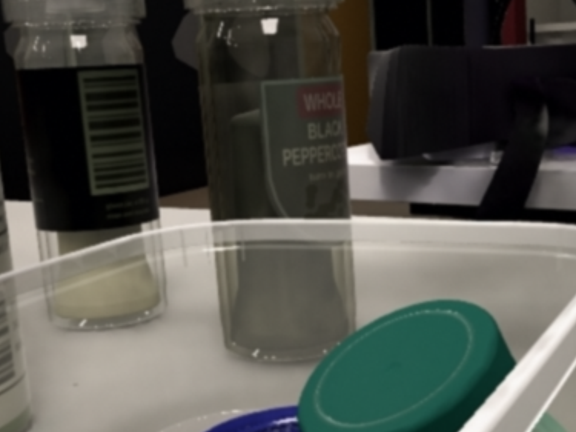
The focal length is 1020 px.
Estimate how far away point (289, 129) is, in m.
0.291
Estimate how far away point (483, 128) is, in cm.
62.6
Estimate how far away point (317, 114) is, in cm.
29.5
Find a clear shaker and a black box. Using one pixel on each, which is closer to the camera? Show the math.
Clear shaker: at (82, 165), depth ≈ 34.2 cm
Black box: at (487, 109), depth ≈ 62.4 cm
Compare the depths: 34.2 < 62.4
Answer: clear shaker
